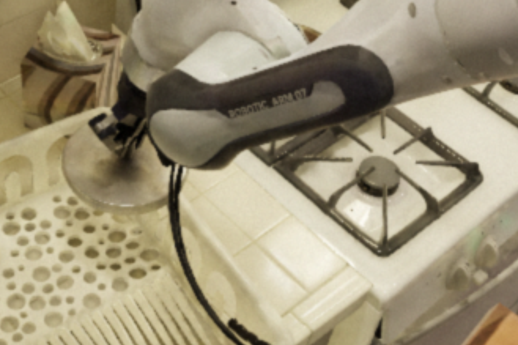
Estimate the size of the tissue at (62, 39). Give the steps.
True span: about 8.2 cm
Edges: (48, 11), (73, 61)
Apparent span = sqrt((73 - 48)^2 + (61 - 11)^2) = 56 px
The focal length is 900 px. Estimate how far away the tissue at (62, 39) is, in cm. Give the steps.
Depth = focal length * true span / apparent span = 900 * 8.2 / 56 = 131.8 cm
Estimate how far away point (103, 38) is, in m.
1.318
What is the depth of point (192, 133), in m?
0.771
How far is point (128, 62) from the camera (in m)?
0.914
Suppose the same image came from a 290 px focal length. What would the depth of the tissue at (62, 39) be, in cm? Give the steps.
Depth = focal length * true span / apparent span = 290 * 8.2 / 56 = 42.5 cm
